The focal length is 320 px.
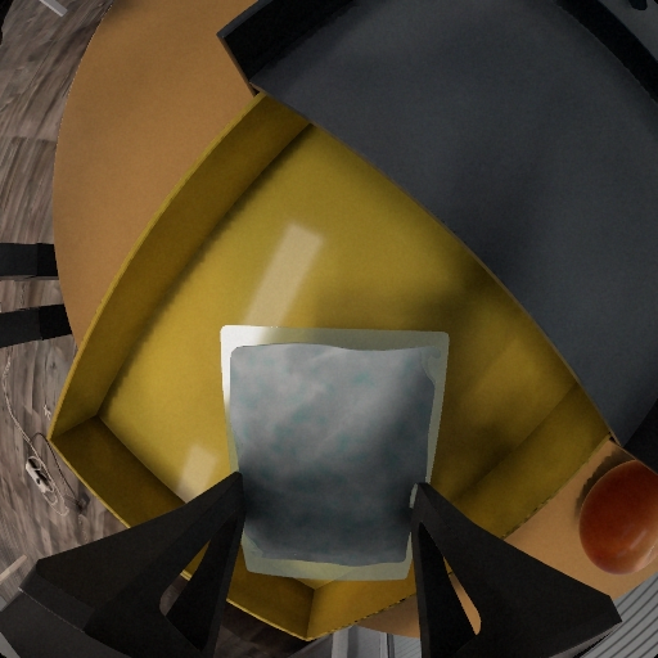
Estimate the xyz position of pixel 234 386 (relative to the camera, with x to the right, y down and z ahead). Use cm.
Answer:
(-2.8, 1.7, 9.1)

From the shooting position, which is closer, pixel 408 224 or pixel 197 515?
pixel 197 515

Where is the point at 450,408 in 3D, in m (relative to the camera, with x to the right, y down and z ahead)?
(0.058, 0.038, 0.142)

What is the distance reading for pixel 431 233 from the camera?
0.429 feet

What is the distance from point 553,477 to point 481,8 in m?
0.196

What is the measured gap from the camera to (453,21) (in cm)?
6.9

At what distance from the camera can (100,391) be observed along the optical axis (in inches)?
5.91

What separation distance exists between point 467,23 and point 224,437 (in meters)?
0.214

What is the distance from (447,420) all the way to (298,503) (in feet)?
0.280

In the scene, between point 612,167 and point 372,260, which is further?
point 372,260

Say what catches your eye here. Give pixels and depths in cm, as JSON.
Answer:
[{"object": "small plastic package", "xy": [342, 432], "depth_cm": 8.7}]

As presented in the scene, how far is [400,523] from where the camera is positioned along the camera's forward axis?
9.3 cm

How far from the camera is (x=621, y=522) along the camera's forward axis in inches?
3.84

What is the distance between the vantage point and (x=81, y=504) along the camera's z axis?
44.86 inches

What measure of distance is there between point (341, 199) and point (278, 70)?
6.5cm

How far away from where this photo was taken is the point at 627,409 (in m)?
0.082

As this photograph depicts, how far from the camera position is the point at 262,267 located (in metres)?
0.140
